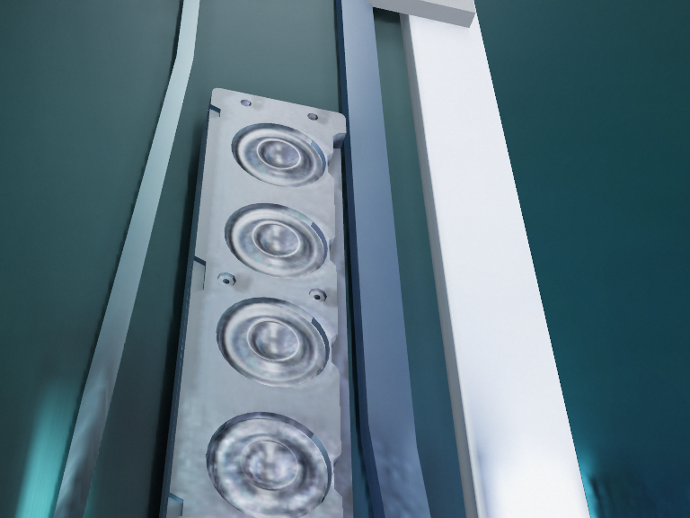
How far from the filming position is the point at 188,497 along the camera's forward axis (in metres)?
0.289

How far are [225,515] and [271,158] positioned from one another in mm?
156

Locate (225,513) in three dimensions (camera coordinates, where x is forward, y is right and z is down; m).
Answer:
(0.289, -0.032, 0.068)

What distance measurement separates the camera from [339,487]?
1.034 ft

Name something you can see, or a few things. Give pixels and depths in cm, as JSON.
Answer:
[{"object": "long metal block", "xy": [193, 495], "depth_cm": 29.0}]

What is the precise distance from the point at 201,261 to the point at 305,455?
0.079 metres

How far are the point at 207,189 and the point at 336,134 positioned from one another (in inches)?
2.63

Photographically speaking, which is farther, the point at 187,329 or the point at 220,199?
the point at 220,199

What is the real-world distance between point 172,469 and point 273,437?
1.26 inches

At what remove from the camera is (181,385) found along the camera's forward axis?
1.034 ft

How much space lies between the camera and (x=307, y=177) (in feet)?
1.312

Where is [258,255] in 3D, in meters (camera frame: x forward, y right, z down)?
(0.363, -0.029, -0.001)

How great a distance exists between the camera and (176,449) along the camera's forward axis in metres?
0.299

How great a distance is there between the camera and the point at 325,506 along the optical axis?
299 millimetres

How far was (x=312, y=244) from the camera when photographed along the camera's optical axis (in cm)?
37.5

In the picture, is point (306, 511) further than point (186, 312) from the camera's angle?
No

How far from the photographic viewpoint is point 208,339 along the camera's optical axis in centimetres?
33.0

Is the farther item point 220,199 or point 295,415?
point 220,199
